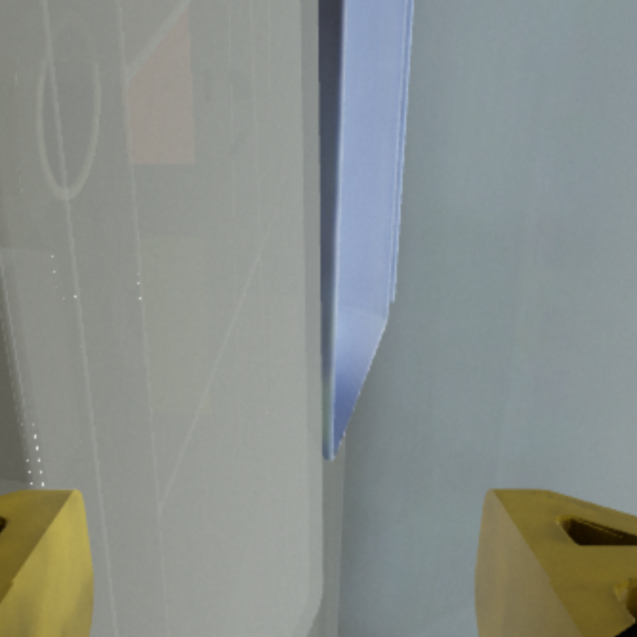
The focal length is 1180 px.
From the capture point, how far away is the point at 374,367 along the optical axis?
112.7cm

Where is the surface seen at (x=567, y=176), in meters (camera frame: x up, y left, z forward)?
(0.119, -0.209, 0.994)

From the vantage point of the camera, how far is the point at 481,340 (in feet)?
3.585

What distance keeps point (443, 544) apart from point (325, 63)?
1.033 meters

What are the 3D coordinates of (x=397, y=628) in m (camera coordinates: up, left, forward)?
(-0.347, -0.089, 1.311)

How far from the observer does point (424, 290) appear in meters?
1.074

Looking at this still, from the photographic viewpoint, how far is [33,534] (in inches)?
3.50

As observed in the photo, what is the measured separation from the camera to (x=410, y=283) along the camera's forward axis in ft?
3.515

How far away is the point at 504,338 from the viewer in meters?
1.088

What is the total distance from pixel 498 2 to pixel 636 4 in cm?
10.4

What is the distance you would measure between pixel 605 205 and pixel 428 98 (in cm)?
17.7

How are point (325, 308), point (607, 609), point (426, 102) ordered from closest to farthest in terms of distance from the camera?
point (607, 609) < point (325, 308) < point (426, 102)

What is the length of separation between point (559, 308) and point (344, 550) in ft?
1.233

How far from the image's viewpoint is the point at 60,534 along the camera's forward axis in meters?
0.094

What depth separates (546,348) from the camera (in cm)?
108.7

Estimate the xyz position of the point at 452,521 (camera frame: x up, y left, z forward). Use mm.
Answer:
(-210, -139, 1215)

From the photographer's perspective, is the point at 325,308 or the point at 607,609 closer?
the point at 607,609

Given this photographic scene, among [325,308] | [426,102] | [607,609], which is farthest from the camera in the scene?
[426,102]

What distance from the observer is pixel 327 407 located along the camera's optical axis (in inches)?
11.71

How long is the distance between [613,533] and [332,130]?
0.177 m

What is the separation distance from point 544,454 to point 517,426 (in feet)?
0.141
